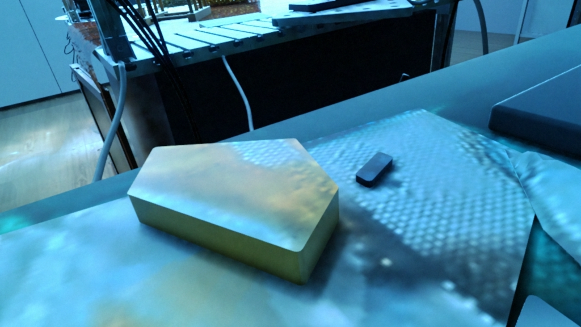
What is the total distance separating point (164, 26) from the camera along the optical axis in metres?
0.74

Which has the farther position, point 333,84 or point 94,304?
point 333,84

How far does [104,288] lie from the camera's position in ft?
0.40

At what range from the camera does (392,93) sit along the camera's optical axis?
271 mm

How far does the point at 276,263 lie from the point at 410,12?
508 mm

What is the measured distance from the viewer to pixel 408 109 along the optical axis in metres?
0.24

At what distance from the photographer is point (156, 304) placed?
11.4 cm

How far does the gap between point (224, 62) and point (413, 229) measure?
0.42 metres

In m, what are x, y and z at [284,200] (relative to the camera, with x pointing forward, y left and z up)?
(0.130, 0.002, -0.014)

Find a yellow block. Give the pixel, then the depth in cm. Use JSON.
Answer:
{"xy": [265, 202], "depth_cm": 13.0}

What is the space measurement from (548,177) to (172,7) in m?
1.36

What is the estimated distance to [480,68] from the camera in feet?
0.99

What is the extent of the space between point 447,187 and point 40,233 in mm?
188

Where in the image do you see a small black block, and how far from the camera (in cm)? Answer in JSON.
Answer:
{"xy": [377, 167], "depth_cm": 16.6}

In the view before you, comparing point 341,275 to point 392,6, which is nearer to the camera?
point 341,275

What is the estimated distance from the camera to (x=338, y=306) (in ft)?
0.35

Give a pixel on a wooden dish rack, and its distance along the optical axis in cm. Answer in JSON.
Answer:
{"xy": [164, 15], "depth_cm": 86.2}

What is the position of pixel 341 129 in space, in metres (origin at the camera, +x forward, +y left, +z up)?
(0.223, -0.034, 0.022)

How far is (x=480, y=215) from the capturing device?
135 mm

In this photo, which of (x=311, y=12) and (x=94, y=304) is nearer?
(x=94, y=304)
